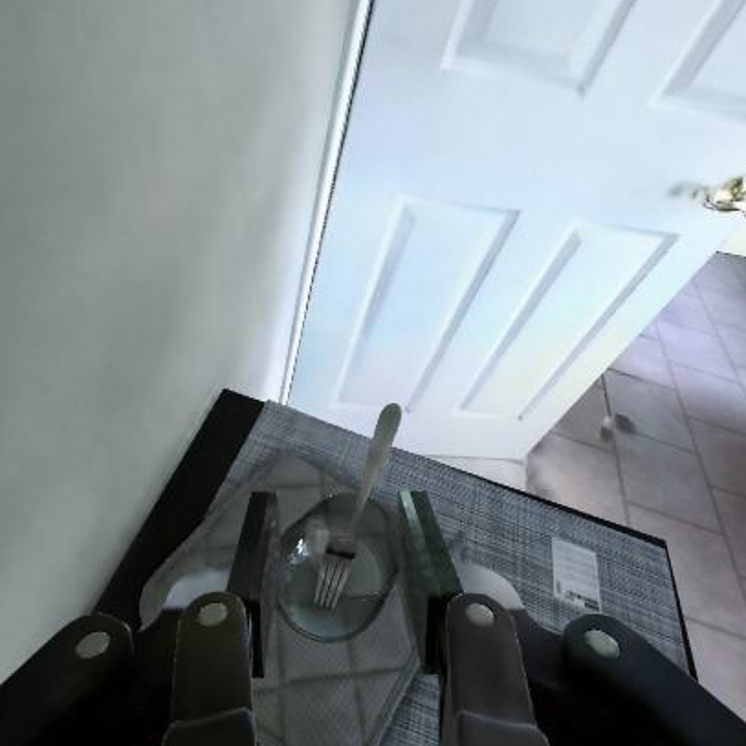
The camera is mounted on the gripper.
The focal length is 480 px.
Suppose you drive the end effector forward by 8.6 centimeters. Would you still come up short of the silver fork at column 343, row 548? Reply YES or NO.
YES
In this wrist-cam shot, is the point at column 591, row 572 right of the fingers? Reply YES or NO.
YES
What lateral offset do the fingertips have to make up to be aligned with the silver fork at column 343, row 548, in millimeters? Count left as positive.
-12
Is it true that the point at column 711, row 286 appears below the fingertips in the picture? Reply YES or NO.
NO
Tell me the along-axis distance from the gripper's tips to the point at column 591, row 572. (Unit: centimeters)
25.9
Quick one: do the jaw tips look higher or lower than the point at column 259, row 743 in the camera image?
higher
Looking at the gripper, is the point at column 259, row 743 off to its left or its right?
left
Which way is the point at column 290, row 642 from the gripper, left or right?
left
